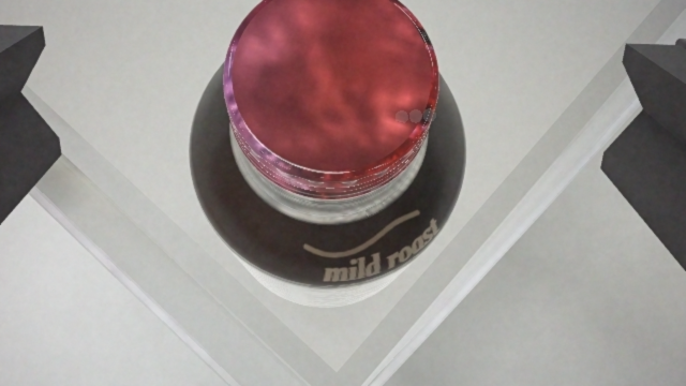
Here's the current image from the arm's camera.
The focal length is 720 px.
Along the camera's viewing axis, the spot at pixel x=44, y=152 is 4.0 in out.
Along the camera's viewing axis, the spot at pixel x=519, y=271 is 10.1 in out.
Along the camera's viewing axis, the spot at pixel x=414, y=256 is 6.5 in out.
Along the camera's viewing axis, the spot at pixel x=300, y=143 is 4.8 in out.
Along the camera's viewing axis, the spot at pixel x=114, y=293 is 9.9 in out.
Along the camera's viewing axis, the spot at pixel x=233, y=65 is 4.9 in out.
